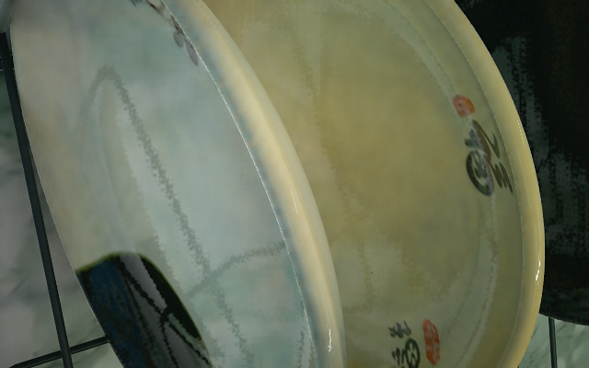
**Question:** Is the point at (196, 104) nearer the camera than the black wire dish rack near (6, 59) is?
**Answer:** Yes.

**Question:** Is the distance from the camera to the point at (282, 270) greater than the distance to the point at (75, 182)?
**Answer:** No.

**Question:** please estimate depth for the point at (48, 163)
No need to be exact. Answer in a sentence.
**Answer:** The estimated depth of the point at (48, 163) from the camera is 20 cm.

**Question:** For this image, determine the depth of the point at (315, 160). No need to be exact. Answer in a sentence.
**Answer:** Relative to the camera, the point at (315, 160) sits at a depth of 19 cm.

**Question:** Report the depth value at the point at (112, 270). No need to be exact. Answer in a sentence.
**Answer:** Measured from the camera, the point at (112, 270) is 21 cm away.

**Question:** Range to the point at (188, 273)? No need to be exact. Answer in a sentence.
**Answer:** The point at (188, 273) appears at a camera distance of 17 cm.

